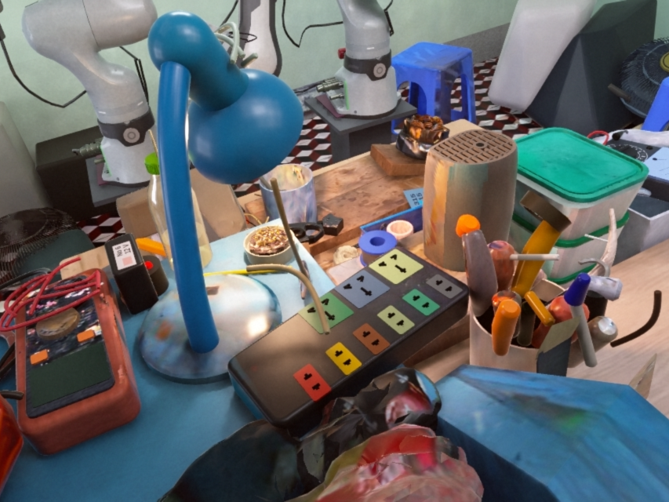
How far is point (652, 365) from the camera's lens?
0.458 m

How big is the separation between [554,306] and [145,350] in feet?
1.292

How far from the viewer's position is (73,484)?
43.7cm

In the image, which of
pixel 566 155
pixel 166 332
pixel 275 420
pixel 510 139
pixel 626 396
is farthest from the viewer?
pixel 566 155

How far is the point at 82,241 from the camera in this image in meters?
1.949

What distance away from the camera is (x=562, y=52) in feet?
7.844

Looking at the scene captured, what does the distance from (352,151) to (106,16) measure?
68.7 cm

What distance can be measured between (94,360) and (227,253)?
225 mm

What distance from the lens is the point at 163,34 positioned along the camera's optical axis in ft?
1.383

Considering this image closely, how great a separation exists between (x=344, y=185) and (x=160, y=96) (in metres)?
0.685

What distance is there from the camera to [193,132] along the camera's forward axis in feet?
1.662

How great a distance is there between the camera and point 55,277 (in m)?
1.826

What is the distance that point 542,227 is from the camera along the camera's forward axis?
0.563 m

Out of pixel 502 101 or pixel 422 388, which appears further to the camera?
pixel 502 101

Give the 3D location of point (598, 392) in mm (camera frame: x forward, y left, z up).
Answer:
(366, -180, -97)

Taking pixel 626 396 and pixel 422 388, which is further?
pixel 422 388

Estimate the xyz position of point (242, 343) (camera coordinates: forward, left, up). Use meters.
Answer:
(0.522, 0.091, -0.092)
